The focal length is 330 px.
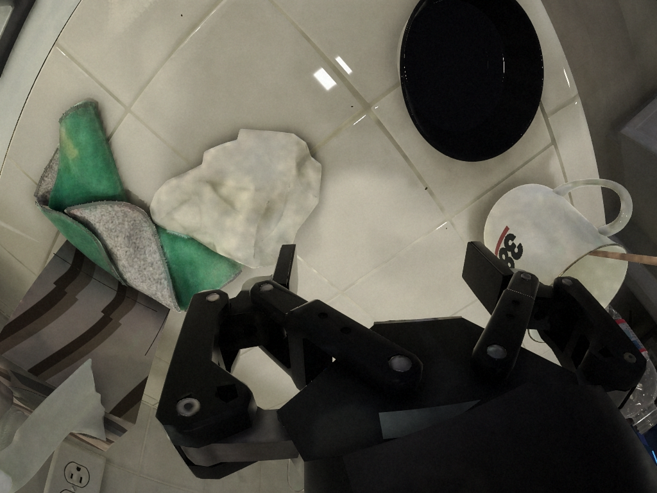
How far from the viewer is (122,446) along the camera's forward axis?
32.7 cm

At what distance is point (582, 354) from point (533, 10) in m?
0.210

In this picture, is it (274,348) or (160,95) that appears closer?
(274,348)

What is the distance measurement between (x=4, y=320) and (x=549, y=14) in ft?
5.535

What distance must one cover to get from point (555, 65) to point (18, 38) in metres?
0.398

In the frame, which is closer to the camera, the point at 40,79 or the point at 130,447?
the point at 40,79

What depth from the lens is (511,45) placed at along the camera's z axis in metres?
0.148

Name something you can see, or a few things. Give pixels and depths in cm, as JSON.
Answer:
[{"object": "green grey cloth", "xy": [79, 208], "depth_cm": 18.5}, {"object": "black pan", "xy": [465, 81], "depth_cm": 16.9}, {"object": "wooden stick", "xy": [624, 257], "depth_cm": 12.2}, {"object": "crumpled white cloth", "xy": [238, 211], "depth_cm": 21.2}]

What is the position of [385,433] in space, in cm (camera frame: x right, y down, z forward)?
(1.2, 3.9, 6.1)

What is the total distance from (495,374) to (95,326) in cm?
24.2

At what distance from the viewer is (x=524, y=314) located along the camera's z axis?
87 millimetres

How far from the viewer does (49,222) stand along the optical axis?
0.711 feet

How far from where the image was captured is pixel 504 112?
0.565ft

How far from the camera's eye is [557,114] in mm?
199

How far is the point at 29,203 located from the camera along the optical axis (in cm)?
20.3

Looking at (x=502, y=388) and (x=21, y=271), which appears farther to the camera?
(x=21, y=271)

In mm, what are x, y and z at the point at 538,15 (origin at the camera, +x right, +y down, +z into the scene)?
(142, -155, 153)

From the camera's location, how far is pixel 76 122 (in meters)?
0.163
